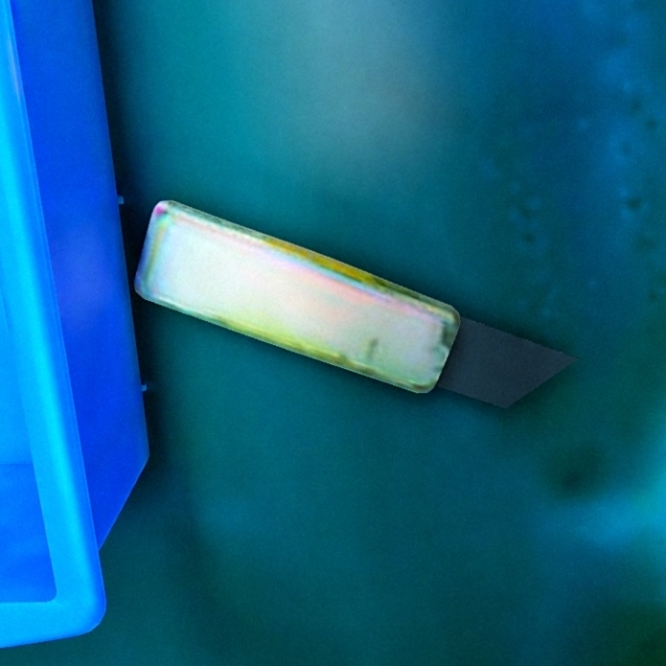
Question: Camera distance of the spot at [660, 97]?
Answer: 17.0 centimetres

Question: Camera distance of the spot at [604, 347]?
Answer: 18.6 centimetres

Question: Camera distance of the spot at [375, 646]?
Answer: 21.3 centimetres

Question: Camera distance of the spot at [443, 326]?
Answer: 17.8 centimetres

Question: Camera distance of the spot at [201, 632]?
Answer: 21.4 centimetres

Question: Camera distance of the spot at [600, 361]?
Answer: 18.7 centimetres

